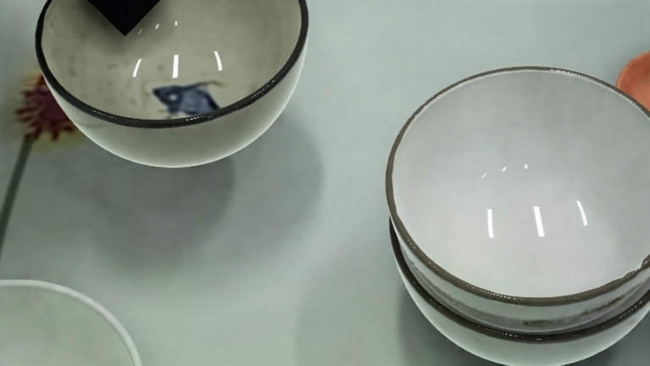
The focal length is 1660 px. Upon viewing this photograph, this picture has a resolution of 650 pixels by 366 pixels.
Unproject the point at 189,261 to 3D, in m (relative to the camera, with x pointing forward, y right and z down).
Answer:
(0.732, -0.060, 0.035)

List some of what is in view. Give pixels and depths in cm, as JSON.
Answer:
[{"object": "brown-rimmed white bowl", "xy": [539, 201], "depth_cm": 69.5}]

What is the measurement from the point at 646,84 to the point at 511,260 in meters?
0.142

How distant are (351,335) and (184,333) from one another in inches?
2.81

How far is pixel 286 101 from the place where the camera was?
2.258ft

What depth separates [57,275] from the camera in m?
0.731

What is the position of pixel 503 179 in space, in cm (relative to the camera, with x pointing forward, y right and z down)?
(69.8, 7.5, -0.2)

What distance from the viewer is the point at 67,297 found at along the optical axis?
2.145 ft

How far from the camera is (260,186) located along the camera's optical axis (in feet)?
2.479

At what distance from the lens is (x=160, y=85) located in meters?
0.738

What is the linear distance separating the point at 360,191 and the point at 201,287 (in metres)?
0.087

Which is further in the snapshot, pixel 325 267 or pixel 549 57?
pixel 549 57

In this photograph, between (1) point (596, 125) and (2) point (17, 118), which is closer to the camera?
(1) point (596, 125)

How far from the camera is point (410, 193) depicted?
0.669 metres

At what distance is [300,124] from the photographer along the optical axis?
0.777 metres

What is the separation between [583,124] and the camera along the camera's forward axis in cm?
68.4

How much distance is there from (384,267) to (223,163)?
0.315ft

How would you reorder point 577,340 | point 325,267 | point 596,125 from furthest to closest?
point 325,267, point 596,125, point 577,340
